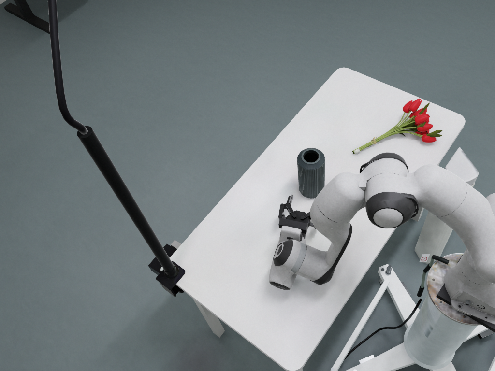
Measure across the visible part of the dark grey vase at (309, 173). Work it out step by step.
True size ≈ 9.4 cm
Opposite edges: (297, 173), (324, 173)
Size in the image = 324 - 297 = 27 px
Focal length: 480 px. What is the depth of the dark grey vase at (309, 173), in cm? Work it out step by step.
Distance from the camera = focal length * true size / size in the image = 480 * 9.4 / 27 = 167.1 cm
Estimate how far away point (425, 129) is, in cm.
178.6
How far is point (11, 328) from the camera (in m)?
2.434
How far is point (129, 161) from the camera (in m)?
2.960
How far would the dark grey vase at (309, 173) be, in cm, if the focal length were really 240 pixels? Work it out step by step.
Distance from the camera = focal length * true size / size in the image = 240 * 9.4 / 27 = 83.6 cm
